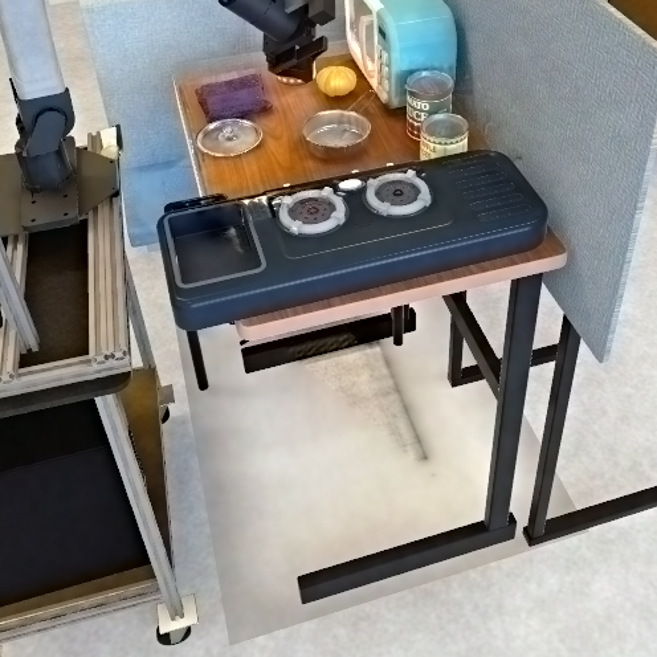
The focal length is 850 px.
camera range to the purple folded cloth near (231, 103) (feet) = 4.2
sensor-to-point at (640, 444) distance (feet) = 5.4
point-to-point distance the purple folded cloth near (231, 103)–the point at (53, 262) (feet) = 1.2
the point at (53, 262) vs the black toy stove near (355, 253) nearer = black toy stove near (355, 253)
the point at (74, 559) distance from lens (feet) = 4.3
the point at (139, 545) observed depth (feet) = 4.3
